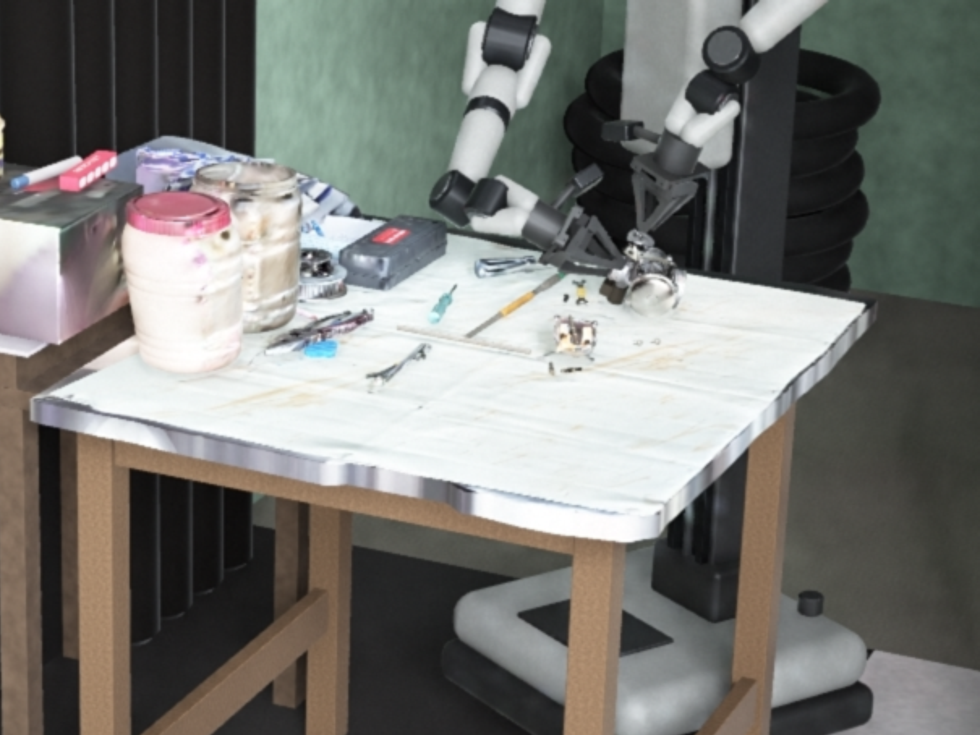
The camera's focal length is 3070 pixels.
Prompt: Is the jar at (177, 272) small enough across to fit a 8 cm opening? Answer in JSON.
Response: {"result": false}

